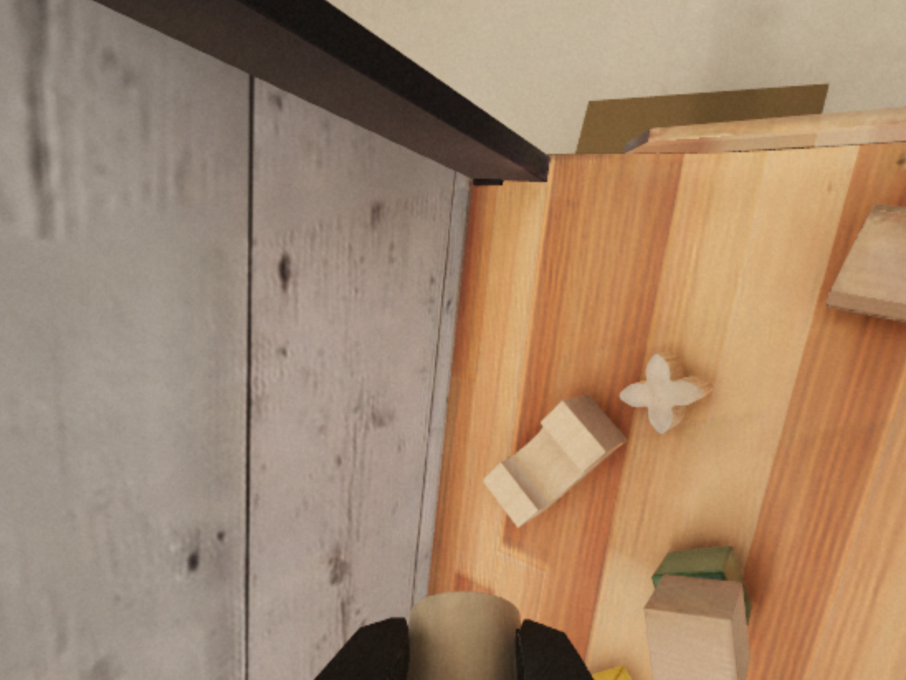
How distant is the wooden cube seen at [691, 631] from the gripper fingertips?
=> approx 9.1cm
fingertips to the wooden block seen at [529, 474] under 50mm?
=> Nope.
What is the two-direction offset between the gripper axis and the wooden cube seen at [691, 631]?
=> Shift 7.4cm right and 2.5cm down.
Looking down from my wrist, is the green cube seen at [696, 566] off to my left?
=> Nope.
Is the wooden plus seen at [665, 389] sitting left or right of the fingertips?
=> Confirmed: right.
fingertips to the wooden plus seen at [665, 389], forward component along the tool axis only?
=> 8.9cm ahead.
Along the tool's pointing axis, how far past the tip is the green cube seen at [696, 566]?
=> Around 7.9cm forward.
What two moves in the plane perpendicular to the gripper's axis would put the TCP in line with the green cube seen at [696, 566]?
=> Move the gripper 8.9cm right and 2.0cm down.
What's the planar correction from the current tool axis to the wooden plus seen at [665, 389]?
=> You'd move 7.5cm right and 5.1cm up.
